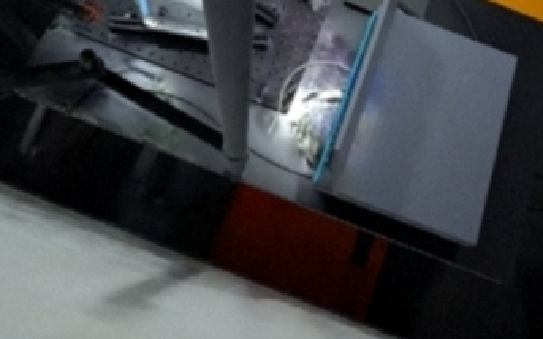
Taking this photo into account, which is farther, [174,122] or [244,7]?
[174,122]

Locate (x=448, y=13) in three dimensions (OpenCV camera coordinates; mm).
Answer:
(397, -349, 898)

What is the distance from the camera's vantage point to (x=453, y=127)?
0.749 meters

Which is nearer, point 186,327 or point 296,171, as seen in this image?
point 186,327

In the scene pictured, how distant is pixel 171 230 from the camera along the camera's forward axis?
156.4cm

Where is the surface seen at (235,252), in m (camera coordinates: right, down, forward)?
(-0.127, 0.295, 1.564)

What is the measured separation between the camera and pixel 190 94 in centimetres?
82.4

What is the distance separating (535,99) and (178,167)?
1.179m

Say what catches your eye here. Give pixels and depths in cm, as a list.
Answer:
- laptop [423,73]: 76.4 cm

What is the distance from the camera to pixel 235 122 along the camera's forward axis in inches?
18.01

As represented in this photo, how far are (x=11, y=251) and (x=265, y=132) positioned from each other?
454mm

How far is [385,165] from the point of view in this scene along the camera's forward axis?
0.727m

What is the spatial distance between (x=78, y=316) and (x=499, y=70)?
30.98 inches

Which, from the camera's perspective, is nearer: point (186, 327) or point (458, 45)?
point (186, 327)

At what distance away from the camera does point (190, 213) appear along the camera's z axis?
5.178 feet

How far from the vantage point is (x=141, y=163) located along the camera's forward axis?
1.464 m

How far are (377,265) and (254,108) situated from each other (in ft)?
3.263

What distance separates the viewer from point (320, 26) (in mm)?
856
